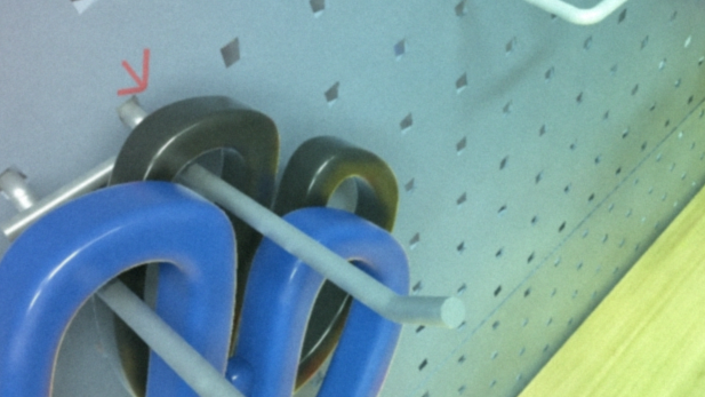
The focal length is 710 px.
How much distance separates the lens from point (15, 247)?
0.10 m

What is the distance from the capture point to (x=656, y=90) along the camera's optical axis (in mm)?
335

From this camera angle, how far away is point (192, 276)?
0.11m

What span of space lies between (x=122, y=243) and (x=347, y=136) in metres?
0.09

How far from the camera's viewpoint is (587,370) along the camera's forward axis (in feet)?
1.28

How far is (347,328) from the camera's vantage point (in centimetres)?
16.7

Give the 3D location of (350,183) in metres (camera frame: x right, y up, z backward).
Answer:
(-0.001, 0.004, -0.191)

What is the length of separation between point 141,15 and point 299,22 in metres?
0.04

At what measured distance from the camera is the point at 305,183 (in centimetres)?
14.8

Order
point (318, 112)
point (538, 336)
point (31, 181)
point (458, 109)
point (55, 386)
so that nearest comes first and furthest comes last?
point (31, 181)
point (55, 386)
point (318, 112)
point (458, 109)
point (538, 336)

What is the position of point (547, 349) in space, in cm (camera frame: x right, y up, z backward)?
(10.8, -8.4, -39.5)

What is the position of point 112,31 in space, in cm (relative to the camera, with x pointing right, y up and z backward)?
(-4.1, 2.9, -12.2)

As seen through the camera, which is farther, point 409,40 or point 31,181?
point 409,40

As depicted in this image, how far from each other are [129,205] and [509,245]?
0.692ft

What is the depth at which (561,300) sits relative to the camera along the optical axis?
373 mm

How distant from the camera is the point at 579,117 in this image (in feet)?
0.93

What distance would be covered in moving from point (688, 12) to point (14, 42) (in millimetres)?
297

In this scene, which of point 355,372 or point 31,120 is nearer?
point 31,120

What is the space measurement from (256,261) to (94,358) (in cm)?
4.6

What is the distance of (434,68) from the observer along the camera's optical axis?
0.642ft

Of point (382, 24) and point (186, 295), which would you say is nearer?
point (186, 295)

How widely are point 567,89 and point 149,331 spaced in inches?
8.10

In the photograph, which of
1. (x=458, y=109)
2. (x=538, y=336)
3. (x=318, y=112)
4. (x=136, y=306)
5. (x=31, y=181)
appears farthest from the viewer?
(x=538, y=336)
